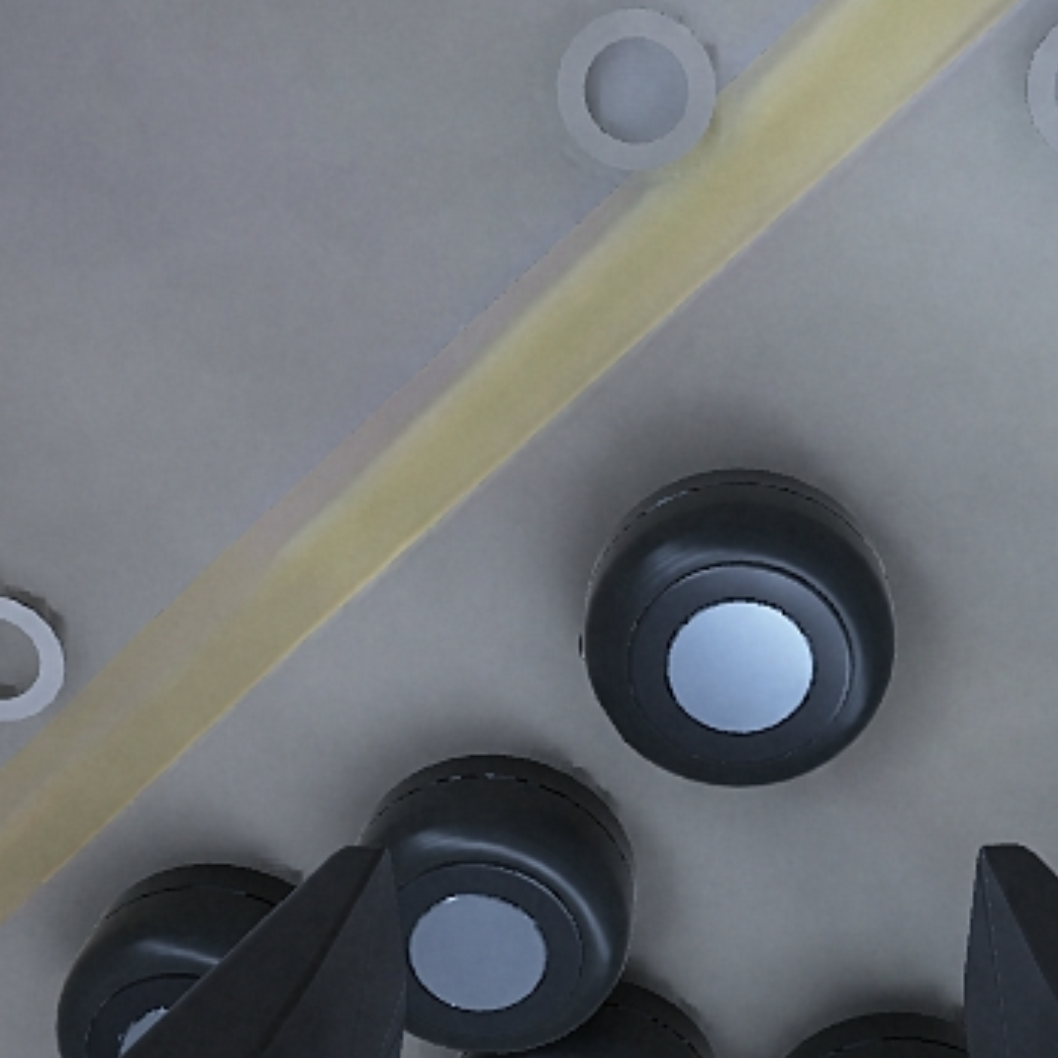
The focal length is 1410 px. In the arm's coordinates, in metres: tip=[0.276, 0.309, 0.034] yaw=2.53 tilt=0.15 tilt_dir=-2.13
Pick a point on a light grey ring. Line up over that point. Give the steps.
Light grey ring: pixel (671, 150)
Where the gripper would land: (693, 648)
Error right in the picture ≈ -0.002 m
Error up in the picture ≈ 0.043 m
Picture right, in the arm's axes = (cos(yaw), sin(yaw)) = (cos(2.53), sin(2.53)) = (-0.819, 0.574)
Picture up, in the arm's axes = (-sin(yaw), cos(yaw)) = (-0.574, -0.819)
Move = error right × picture right + error up × picture up = -0.002 × (-0.819, 0.574) + 0.043 × (-0.574, -0.819) = (-0.023, -0.036) m
New position = tip + move = (0.276, 0.309) + (-0.023, -0.036) = (0.253, 0.273) m
Distance to move = √((-0.023)² + (-0.036)²) = 0.043 m
Lined up to begin with (within 0.02 m)? 0.043 ≥ 0.02, so no
